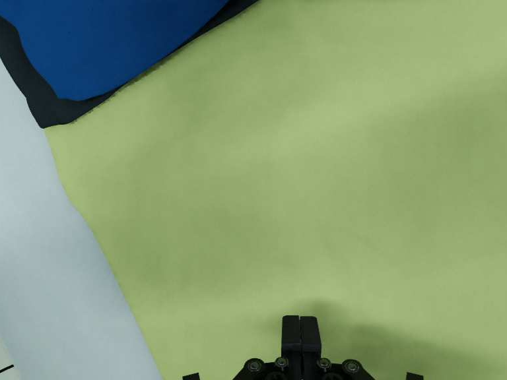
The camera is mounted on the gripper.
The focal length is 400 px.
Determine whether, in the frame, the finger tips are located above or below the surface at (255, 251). Below.
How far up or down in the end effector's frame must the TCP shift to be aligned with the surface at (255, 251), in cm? Up 1.9 cm.
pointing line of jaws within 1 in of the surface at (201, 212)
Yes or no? No.
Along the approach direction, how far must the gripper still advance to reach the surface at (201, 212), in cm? Roughly 5.1 cm.
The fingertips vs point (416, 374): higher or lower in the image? Higher.
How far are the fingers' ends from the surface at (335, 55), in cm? Roughly 11.6 cm.
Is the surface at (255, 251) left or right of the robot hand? Left.
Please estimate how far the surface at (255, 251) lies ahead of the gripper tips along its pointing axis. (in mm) Roughly 34 mm.
